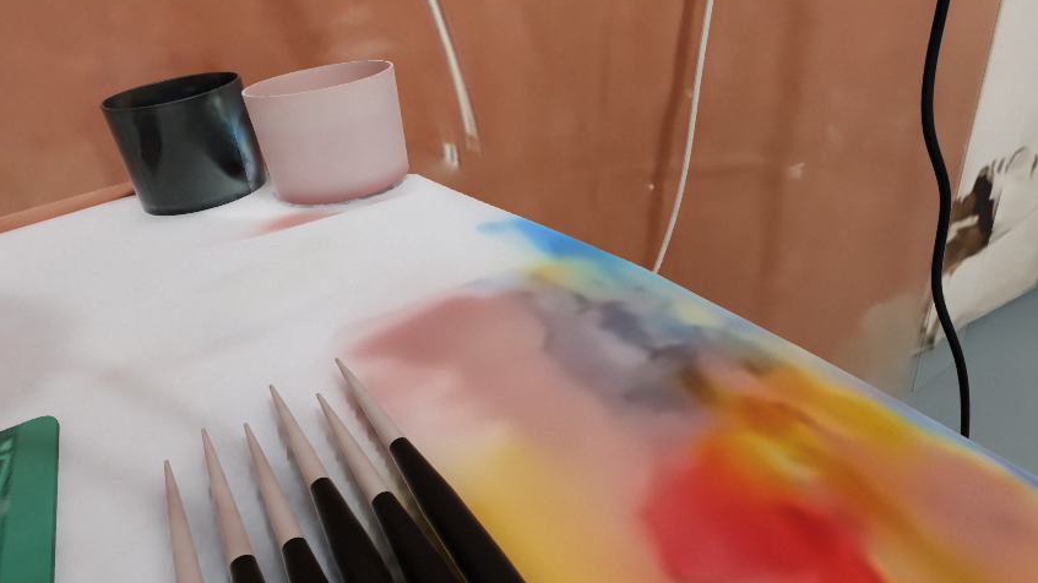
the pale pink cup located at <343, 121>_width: 66 millimetres
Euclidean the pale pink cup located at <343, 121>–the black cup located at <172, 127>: 81 millimetres
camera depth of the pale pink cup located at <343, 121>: 281 millimetres
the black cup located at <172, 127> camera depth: 294 millimetres
